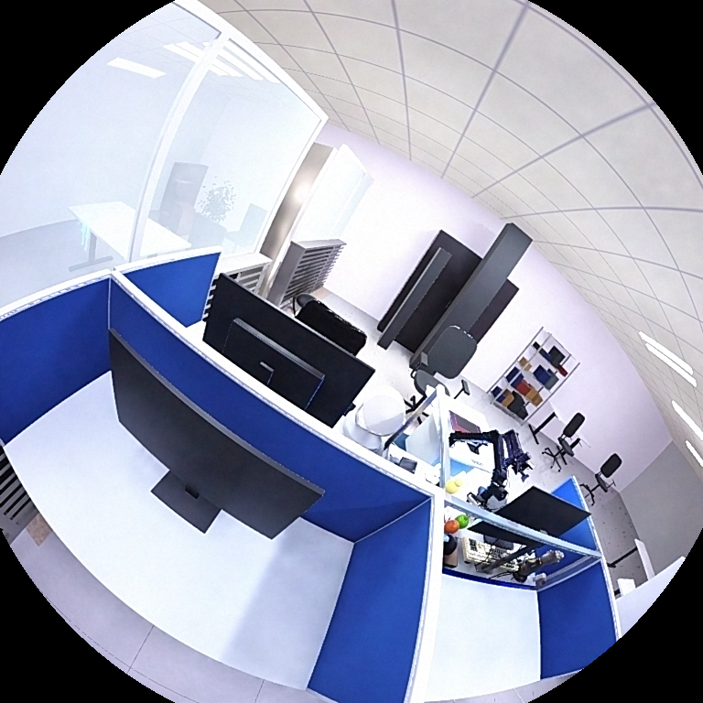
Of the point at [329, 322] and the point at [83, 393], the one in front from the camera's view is the point at [83, 393].
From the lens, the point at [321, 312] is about 1.713 m away.
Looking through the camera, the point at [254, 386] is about 0.629 m away.
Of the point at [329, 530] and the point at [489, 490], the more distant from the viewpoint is the point at [489, 490].
